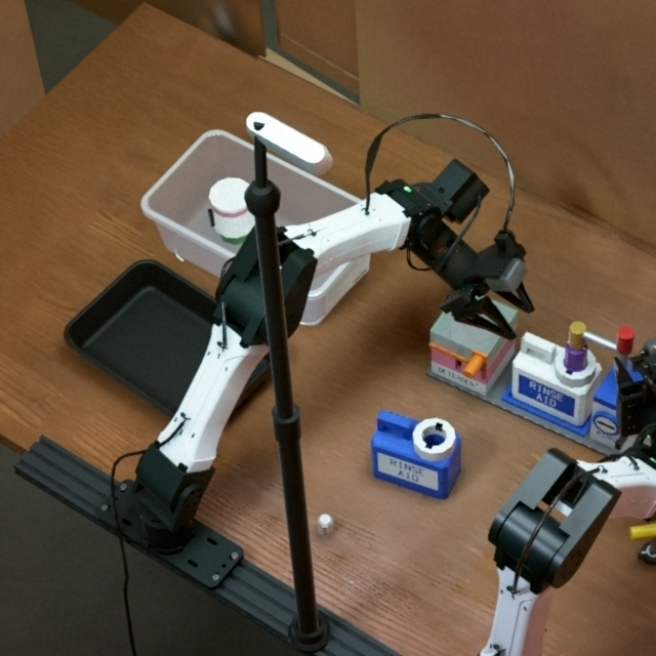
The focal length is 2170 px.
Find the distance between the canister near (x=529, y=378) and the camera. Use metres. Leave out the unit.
2.88
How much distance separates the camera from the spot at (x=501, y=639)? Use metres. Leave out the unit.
2.45
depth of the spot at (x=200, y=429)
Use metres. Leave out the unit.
2.67
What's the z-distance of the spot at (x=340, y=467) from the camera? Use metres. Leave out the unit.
2.89
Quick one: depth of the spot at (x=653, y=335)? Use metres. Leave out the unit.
3.00
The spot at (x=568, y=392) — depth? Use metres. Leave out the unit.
2.85
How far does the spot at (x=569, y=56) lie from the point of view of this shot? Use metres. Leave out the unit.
2.90
